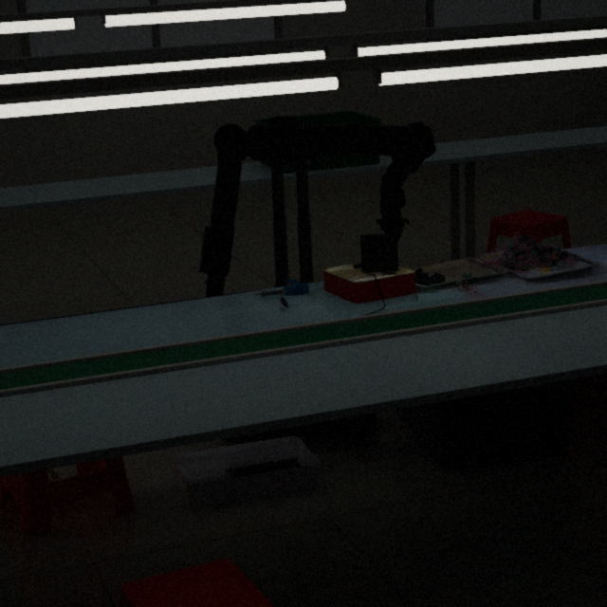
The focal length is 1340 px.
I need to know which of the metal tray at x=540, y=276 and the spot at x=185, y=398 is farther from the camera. metal tray at x=540, y=276
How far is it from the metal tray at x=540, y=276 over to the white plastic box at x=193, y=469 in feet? 4.8
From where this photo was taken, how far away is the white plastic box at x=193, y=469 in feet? 16.0
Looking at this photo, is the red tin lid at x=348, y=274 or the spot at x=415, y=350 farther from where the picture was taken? red tin lid at x=348, y=274
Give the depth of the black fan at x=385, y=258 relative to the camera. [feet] 14.4
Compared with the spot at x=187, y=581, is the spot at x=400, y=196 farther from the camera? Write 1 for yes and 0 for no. 1
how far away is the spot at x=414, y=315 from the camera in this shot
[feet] 13.5
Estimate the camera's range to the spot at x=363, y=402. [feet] 11.1
